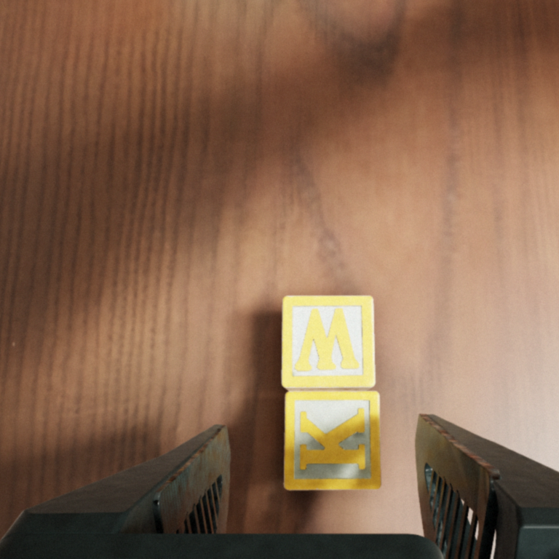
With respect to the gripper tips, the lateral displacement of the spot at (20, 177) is 120 millimetres to the left.
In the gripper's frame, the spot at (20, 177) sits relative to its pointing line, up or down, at 63 millimetres up.
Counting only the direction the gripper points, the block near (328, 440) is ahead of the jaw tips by 8 millimetres.
